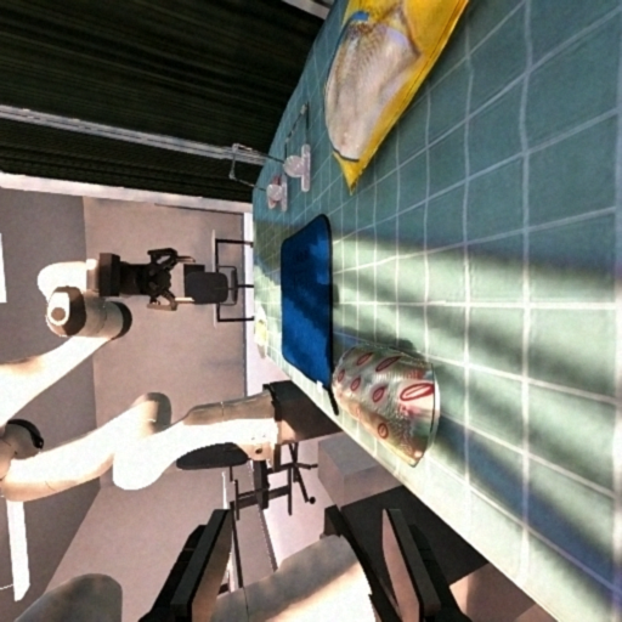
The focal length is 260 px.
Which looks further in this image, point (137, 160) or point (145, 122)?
point (137, 160)

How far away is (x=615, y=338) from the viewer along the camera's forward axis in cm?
12.7

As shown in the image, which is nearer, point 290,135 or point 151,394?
point 290,135

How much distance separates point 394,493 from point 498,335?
1.283 feet

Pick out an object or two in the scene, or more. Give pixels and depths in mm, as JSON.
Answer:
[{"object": "silver packet", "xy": [365, 394], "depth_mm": 262}, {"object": "blue towel", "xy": [305, 253], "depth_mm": 501}, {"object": "yellow bag", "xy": [377, 60], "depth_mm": 222}, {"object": "stand", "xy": [293, 169], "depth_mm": 470}]

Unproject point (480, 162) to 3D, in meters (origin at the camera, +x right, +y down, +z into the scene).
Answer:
(0.123, -0.108, 0.186)

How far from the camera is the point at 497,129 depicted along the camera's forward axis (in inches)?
6.87

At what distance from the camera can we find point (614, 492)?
129 mm

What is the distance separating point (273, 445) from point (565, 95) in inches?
32.18

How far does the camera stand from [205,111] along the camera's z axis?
33.01 inches

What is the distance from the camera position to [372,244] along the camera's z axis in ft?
1.013

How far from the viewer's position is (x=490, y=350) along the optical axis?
18.3 cm

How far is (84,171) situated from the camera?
118.4 cm

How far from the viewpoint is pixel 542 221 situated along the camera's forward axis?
0.153 m

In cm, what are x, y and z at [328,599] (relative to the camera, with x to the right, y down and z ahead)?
(2.1, 34.1, 30.3)

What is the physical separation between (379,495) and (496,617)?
20.4 centimetres

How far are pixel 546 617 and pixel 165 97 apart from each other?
1872 millimetres

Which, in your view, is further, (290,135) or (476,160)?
(290,135)
